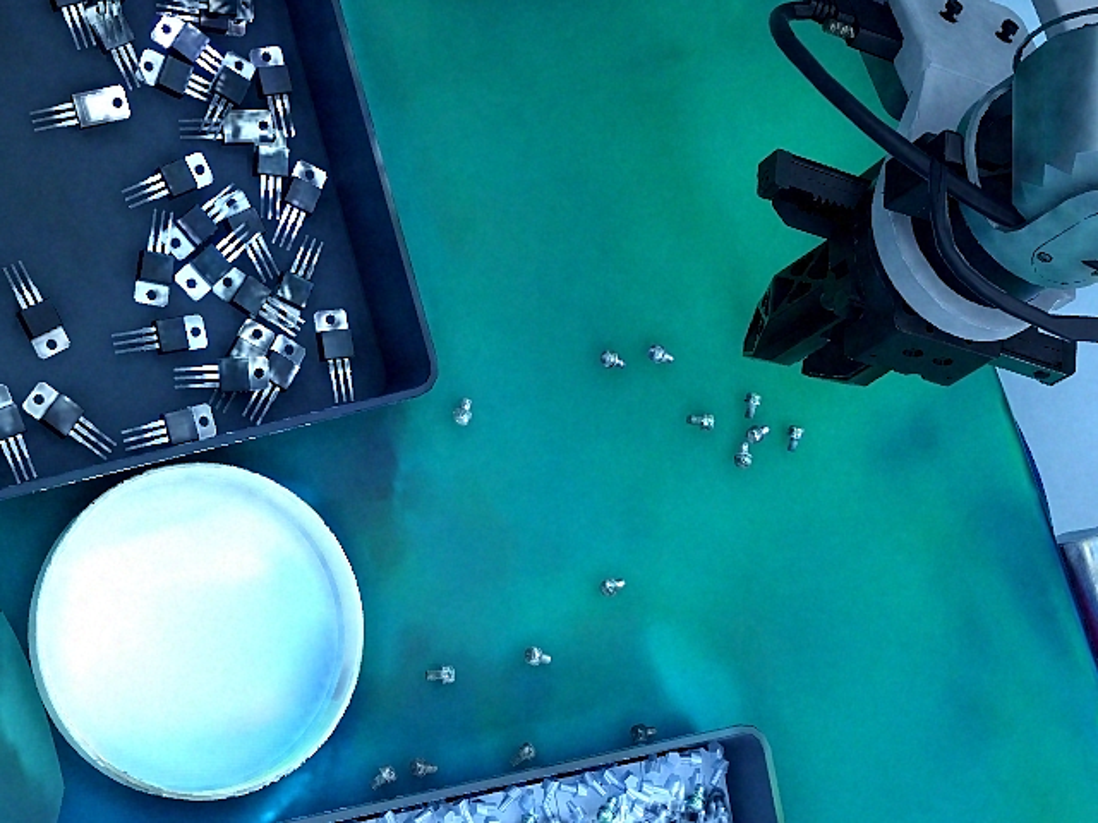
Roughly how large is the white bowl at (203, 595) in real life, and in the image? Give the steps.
Physical size ≈ 9.9 cm
Edge pixels: (195, 462), (195, 800)
Apparent size = 800 - 462 = 338 px
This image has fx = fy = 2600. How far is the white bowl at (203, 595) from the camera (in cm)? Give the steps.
Distance = focal length × physical size / apparent size = 2600 × 9.9 / 338 = 76.2 cm
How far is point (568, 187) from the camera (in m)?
0.838
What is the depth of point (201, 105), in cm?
78.9
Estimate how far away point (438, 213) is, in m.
0.818
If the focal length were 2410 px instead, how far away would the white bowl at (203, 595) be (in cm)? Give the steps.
Distance = focal length × physical size / apparent size = 2410 × 9.9 / 338 = 70.6 cm
